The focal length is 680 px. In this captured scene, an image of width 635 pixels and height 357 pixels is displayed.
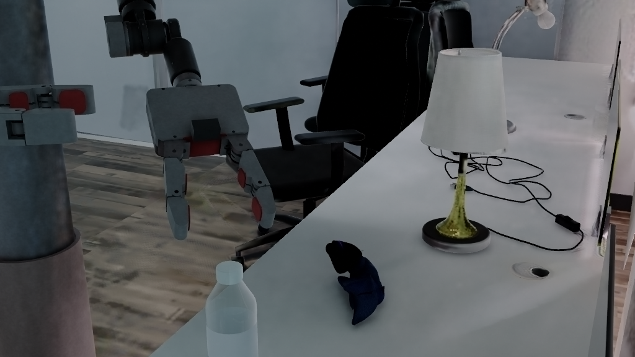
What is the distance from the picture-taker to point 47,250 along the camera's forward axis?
1.065 m

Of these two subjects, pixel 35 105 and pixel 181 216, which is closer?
pixel 35 105

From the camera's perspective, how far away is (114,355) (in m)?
2.257

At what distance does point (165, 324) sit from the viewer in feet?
7.995

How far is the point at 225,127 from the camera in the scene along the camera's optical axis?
3.419ft

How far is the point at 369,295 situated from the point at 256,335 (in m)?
0.311

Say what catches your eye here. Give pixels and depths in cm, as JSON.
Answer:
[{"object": "divider panel", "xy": [599, 342], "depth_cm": 67.4}, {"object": "dark blue cloth", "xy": [349, 260], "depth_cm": 113.9}, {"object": "table lamp", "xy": [457, 107], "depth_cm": 121.1}, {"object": "clear water bottle", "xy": [239, 340], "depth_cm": 78.7}]

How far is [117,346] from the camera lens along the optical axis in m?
2.304

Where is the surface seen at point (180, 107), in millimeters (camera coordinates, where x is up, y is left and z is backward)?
(111, 214, -1052)

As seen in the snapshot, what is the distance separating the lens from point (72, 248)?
1097 millimetres

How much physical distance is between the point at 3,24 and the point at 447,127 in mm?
740

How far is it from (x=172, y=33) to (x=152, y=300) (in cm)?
165.0

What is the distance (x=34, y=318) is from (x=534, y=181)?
1.142 meters

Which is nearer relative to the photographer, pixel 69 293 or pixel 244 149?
pixel 244 149

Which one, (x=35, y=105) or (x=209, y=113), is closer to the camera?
(x=35, y=105)

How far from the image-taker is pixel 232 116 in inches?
41.77

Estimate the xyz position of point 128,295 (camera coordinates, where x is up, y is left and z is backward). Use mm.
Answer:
(-455, 737, -2631)

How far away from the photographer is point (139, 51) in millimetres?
1164
